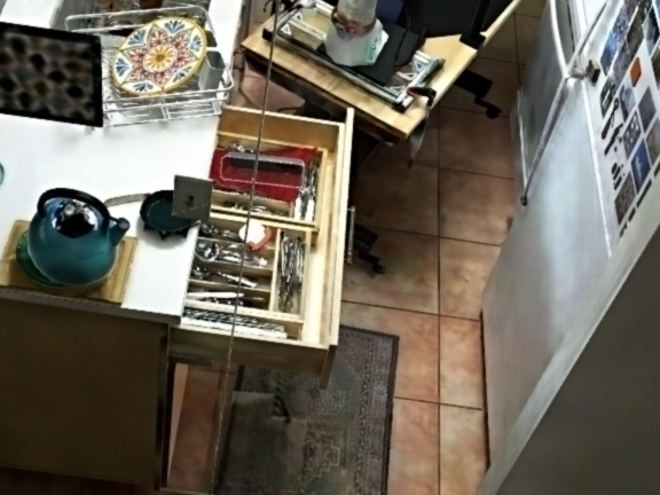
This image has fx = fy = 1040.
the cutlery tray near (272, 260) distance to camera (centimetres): 269
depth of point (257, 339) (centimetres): 241
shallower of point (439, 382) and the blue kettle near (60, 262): blue kettle near (60, 262)
